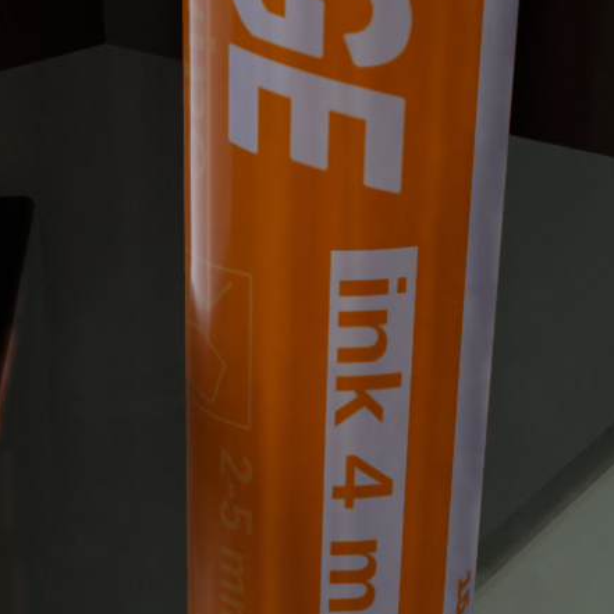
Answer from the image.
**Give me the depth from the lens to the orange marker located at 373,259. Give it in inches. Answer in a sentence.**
The orange marker located at 373,259 is at a depth of 2.9 inches.

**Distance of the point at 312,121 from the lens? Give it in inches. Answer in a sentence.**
The point at 312,121 sits 2.8 inches from the camera.

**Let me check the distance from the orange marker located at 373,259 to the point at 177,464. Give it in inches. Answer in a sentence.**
A string stretched from the orange marker located at 373,259 to the point at 177,464 would measure 3.0 inches.

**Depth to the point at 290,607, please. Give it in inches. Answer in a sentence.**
Along the camera's viewing axis, the point at 290,607 is 3.3 inches out.

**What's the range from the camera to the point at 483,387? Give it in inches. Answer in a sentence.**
The distance between the camera and the point at 483,387 comes out to 3.3 inches.

